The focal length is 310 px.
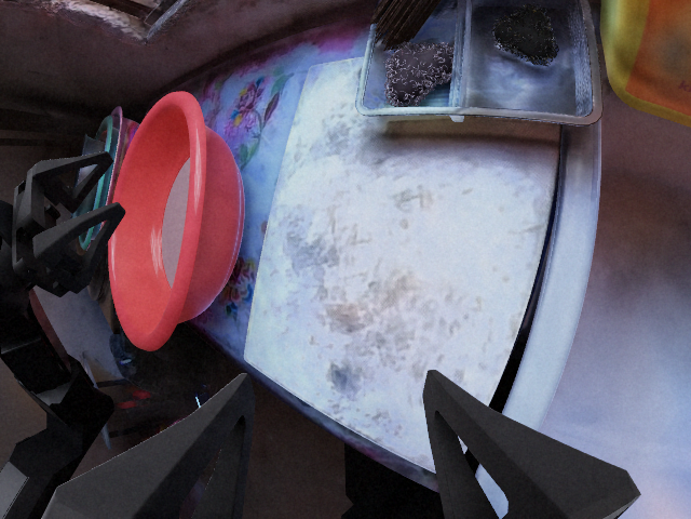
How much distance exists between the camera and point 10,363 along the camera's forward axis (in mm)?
197

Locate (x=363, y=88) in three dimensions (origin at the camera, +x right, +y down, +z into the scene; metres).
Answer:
(0.016, -0.158, 0.261)

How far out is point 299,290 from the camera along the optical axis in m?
0.333

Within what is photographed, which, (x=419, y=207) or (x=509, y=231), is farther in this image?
(x=419, y=207)

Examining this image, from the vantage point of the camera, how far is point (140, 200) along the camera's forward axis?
19.82 inches

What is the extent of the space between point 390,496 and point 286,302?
51.3 centimetres

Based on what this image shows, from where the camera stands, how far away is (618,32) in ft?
0.378

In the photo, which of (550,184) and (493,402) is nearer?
(550,184)

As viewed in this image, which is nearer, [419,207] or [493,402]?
[419,207]

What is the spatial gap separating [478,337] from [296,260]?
7.97 inches

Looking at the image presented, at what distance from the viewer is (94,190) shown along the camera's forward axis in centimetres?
49.9

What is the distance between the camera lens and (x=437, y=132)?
9.99 inches

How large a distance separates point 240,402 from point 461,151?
243 mm

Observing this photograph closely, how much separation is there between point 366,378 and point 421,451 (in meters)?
0.088

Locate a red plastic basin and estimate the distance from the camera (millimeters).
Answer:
(170, 285), 502 millimeters

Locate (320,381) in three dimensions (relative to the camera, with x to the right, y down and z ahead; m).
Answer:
(-0.027, 0.128, 0.313)

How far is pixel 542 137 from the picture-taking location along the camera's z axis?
203mm

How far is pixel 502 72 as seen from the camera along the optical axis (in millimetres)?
217

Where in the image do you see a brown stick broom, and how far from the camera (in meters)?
(402,15), 0.213 meters

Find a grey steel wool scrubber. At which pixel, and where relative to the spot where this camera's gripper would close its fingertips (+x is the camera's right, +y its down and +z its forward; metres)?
(407, 61), offset (0.057, -0.220, 0.133)
